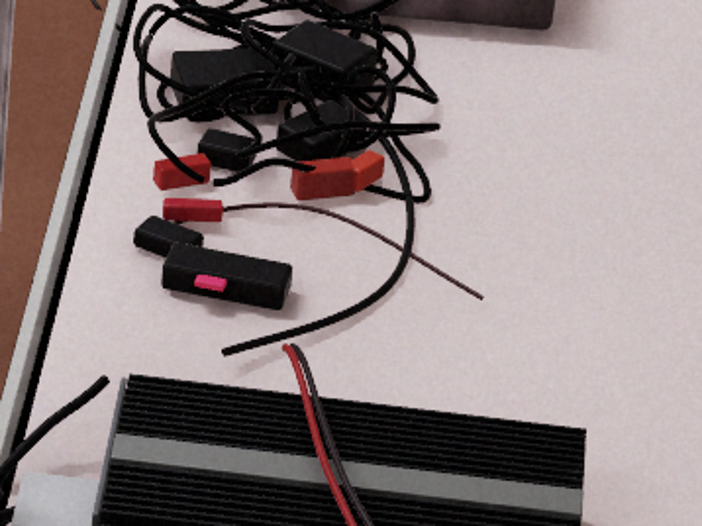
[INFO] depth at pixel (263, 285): 2.57 m
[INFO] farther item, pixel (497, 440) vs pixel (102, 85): Pixel (102, 85)
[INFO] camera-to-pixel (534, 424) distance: 2.42 m
